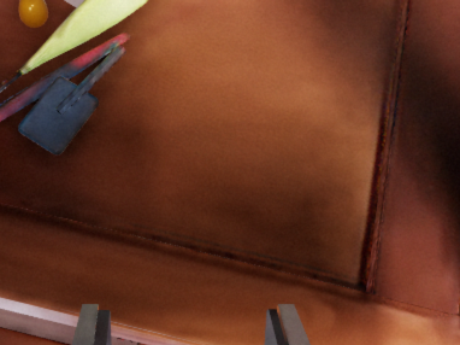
wrist cam: the thin red stick at pixel (5, 111) above or below the jaws' center line, how far
Measure in centimetres. Answer: 2.8 centimeters up in the wrist view.
wrist camera vertical offset from the tool axis to the small orange-yellow ball at pixel (30, 11)
Measure in centimetres. Answer: Offset is 5.7 centimeters up.
Find the left/right offset of the thin red stick at pixel (5, 111) relative to the tips of the gripper. Measure in centimetres. Answer: 6.1 centimeters to the left.
Would moving the gripper 20 centimeters in its pointing direction leave it still before the thin red stick at pixel (5, 111)? Answer: no
Looking down the gripper's axis, how far ahead of the tips is the yellow-green tapered rod at pixel (71, 30) in centimetres? Answer: Approx. 10.6 centimeters.
How far would the fingers have to move in a straight line to touch the dark grey paddle at pixel (48, 122) in centimetres? Answer: About 9.7 centimeters from the dark grey paddle at pixel (48, 122).
Which way and how far, on each of its three axes, should the hand travel to reach point (205, 164) in centimetres? Answer: Move the gripper 0.9 centimeters to the right, 1.1 centimeters up and 7.9 centimeters forward.
In the camera on the hand, the yellow-green tapered rod at pixel (71, 30) is how much up or down from the gripper center line in centimetres? Answer: Go 5.1 centimeters up.
